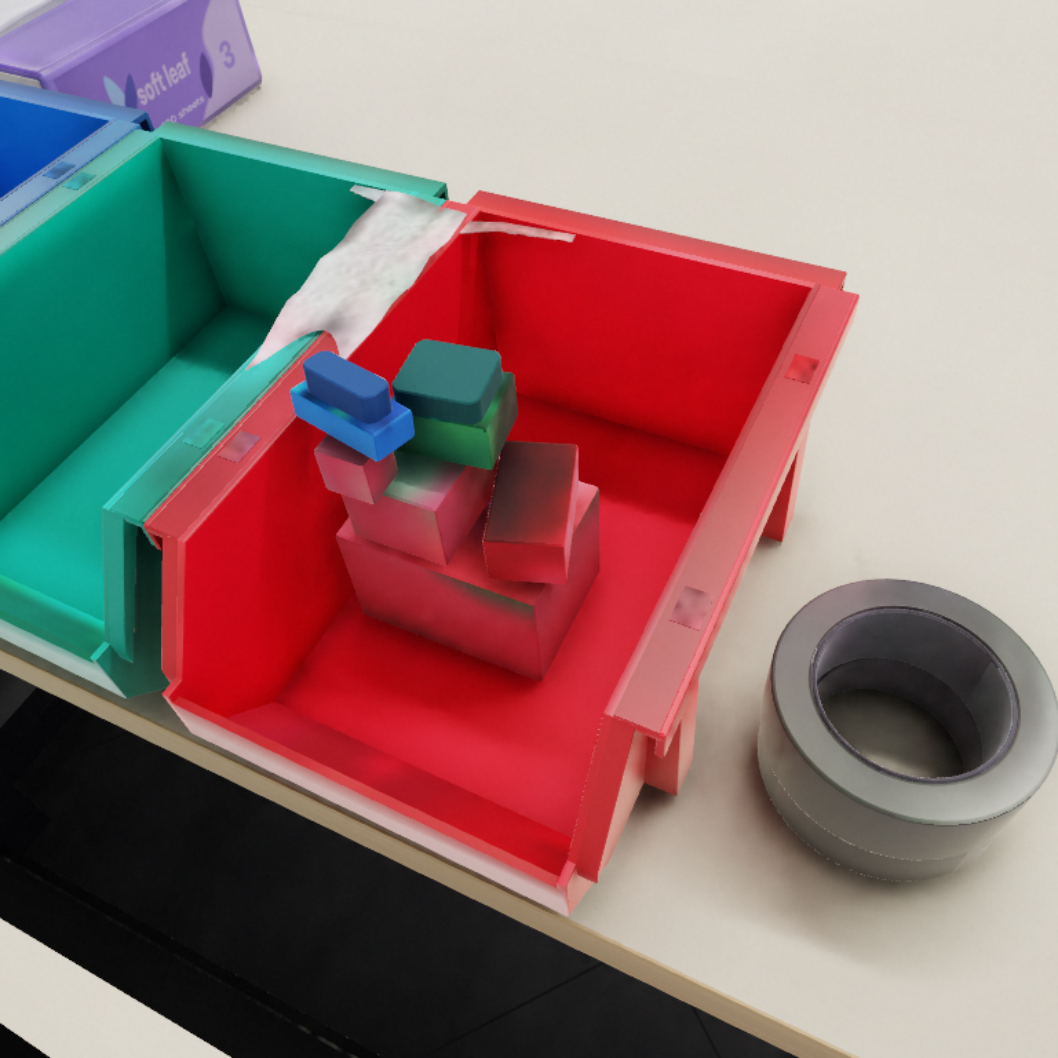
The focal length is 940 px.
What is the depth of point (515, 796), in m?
0.237
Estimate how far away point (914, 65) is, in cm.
46.6
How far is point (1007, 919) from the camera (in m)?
0.215
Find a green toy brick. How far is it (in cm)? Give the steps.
Position in the image: (481, 404)
Edge pixels: (442, 459), (465, 346)
Size in pixels = √((465 - 442)² + (459 - 346)²) = 115 px
Physical size ≈ 2.8 cm
Depth = focal length × physical size / size in pixels = 940 × 2.8 / 115 = 22.9 cm
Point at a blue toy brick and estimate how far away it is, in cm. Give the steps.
Position in the image: (327, 401)
Edge pixels: (304, 376), (411, 437)
Size in pixels = √((411 - 304)² + (437 - 376)²) = 123 px
Physical size ≈ 2.8 cm
Depth = focal length × physical size / size in pixels = 940 × 2.8 / 123 = 21.4 cm
